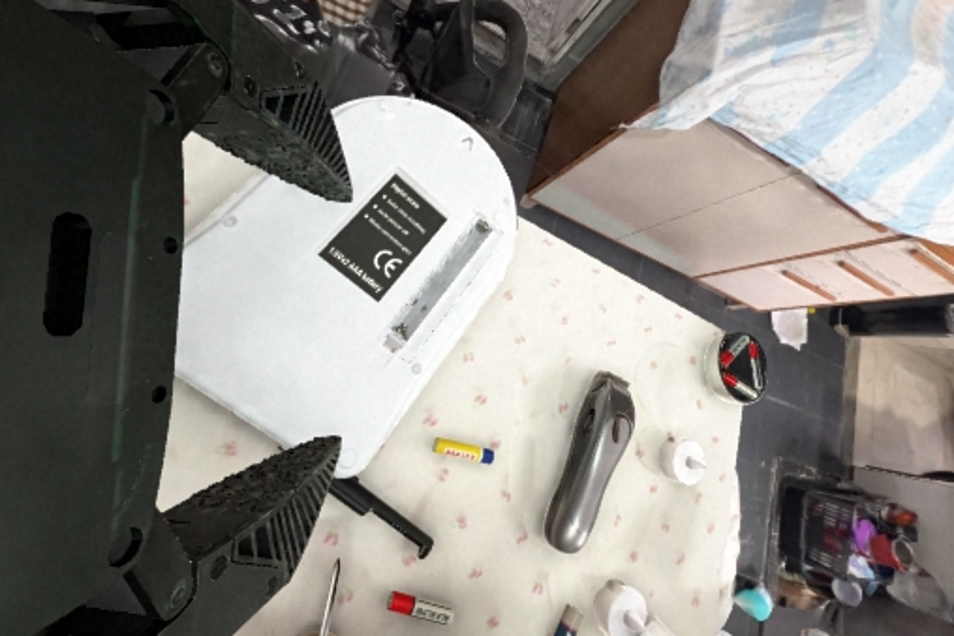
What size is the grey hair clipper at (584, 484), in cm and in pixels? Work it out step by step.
True size ≈ 13.3 cm
Edges: (562, 553), (620, 377)
Size in the image = √((620 − 562)² + (553 − 377)²) = 185 px
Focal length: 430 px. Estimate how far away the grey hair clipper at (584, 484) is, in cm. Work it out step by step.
Distance from the camera = focal length × true size / size in the image = 430 × 13.3 / 185 = 30.9 cm
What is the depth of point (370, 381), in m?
0.251
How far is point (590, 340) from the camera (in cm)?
36.1
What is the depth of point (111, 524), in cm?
6.3
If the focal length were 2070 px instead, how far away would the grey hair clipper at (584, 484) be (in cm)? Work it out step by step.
Distance from the camera = focal length × true size / size in the image = 2070 × 13.3 / 185 = 148.8 cm
